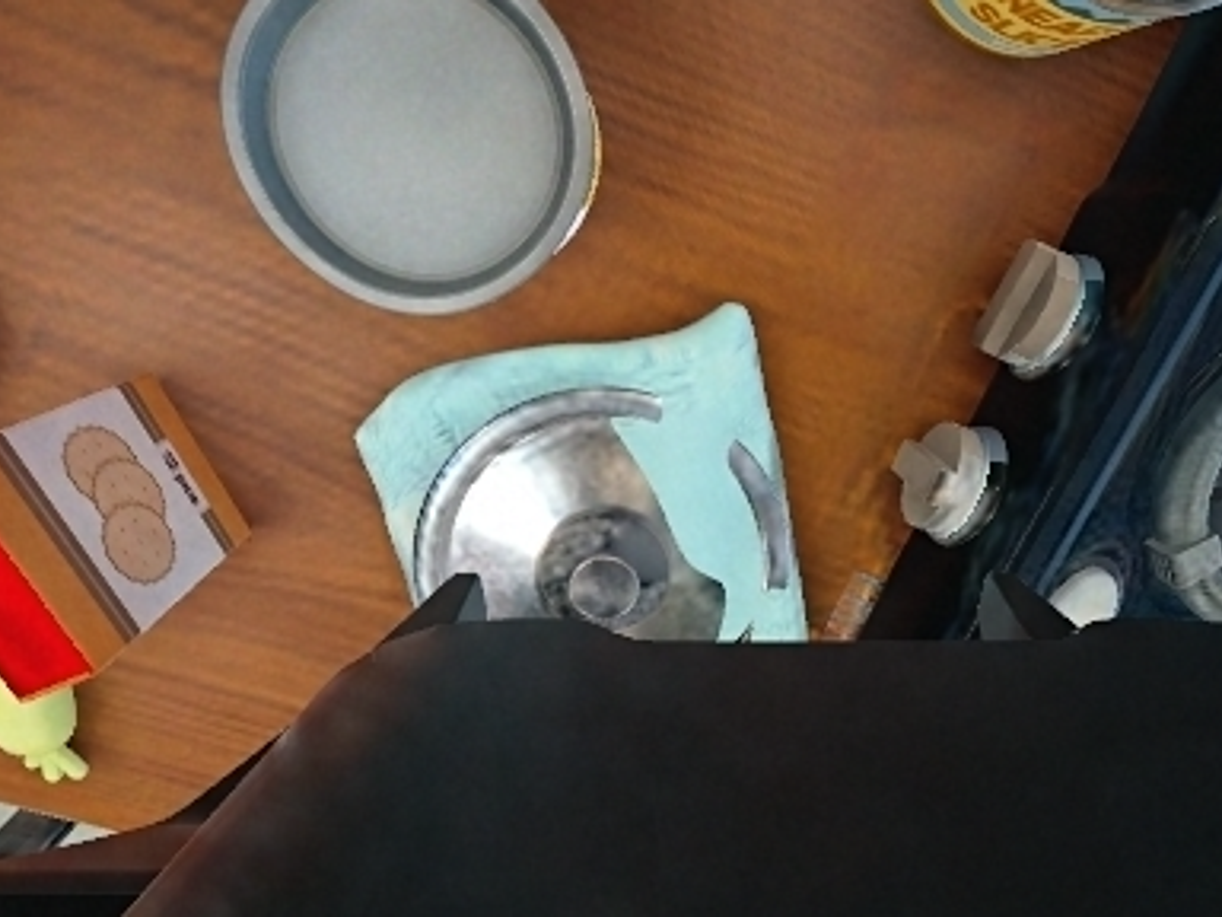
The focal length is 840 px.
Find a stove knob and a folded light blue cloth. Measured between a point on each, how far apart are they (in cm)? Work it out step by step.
Stove knob: pixel (934, 485), depth: about 20.9 cm
Folded light blue cloth: pixel (695, 418), depth: about 21.3 cm
Gap in the image plane: about 6.2 cm
Depth gap = 21.3 - 20.9 = 0.4 cm
Distance = sqrt(gap in the image plane^2 + depth gap^2) = sqrt(6.2^2 + 0.4^2) = 6.2 cm
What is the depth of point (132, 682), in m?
0.243
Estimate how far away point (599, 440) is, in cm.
21.7
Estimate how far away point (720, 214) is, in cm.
21.6
